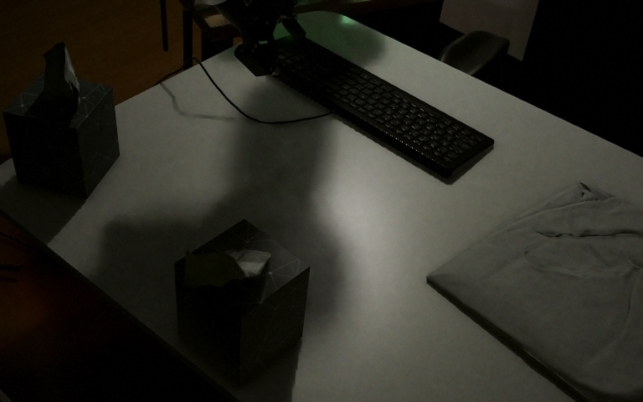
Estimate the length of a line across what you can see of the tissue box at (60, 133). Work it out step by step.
Actual size ≈ 16.9 cm
Opposite edges: (4, 121), (118, 147)
Size in pixels = √((118 − 4)² + (147 − 121)²) = 117 px
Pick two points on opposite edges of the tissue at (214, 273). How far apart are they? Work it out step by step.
Actual size ≈ 8.2 cm
Opposite edges: (184, 275), (261, 272)
Size in pixels = √((261 − 184)² + (275 − 272)²) = 77 px
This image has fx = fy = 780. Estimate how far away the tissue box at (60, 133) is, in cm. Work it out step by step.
Distance = focal length × actual size / size in pixels = 780 × 16.9 / 117 = 112.7 cm
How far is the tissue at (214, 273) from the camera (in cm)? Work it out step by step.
Distance = focal length × actual size / size in pixels = 780 × 8.2 / 77 = 83.1 cm
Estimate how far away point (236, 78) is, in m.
1.366
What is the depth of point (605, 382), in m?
0.920
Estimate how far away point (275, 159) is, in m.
1.208
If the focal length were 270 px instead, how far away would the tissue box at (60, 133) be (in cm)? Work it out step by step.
Distance = focal length × actual size / size in pixels = 270 × 16.9 / 117 = 39.0 cm
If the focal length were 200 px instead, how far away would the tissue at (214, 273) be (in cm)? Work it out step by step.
Distance = focal length × actual size / size in pixels = 200 × 8.2 / 77 = 21.3 cm
